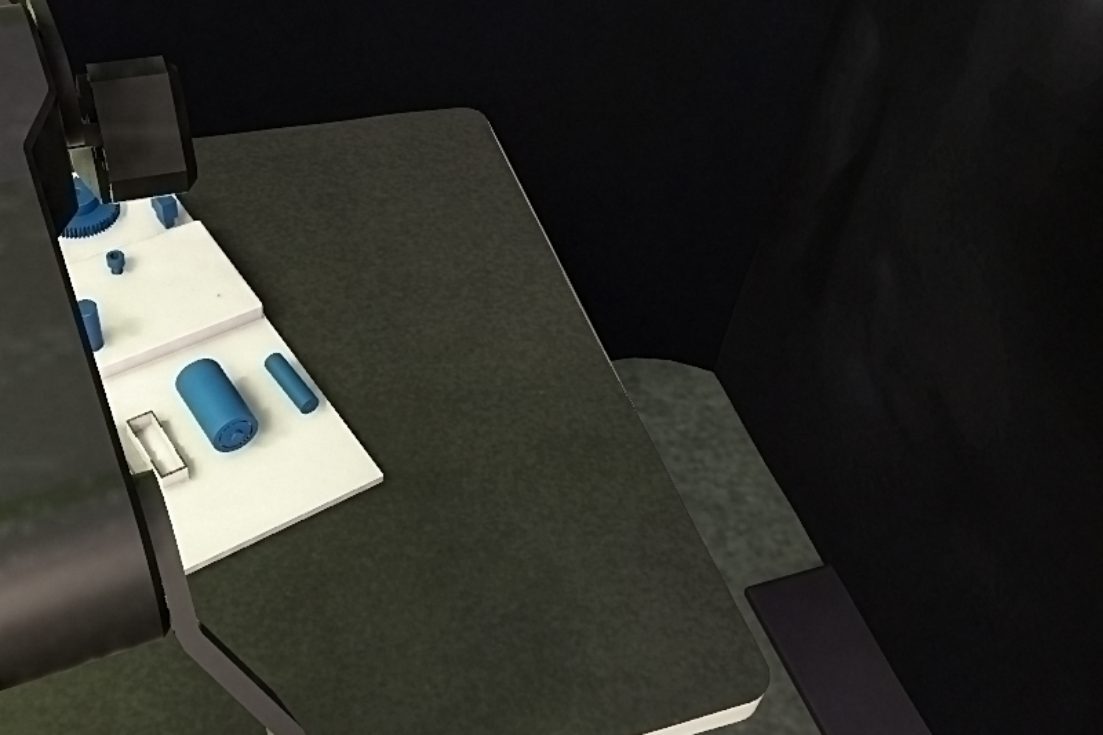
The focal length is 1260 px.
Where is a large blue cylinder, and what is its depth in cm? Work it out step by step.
Location: (218, 403)
Endpoints: (189, 364), (244, 446)
Size in pixels = √((244 - 189)² + (446 - 364)²) = 99 px
True size ≈ 6.6 cm
Depth = focal length × true size / size in pixels = 1260 × 6.6 / 99 = 84.0 cm
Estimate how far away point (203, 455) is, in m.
0.829
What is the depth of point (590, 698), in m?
0.746
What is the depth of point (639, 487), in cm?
85.7
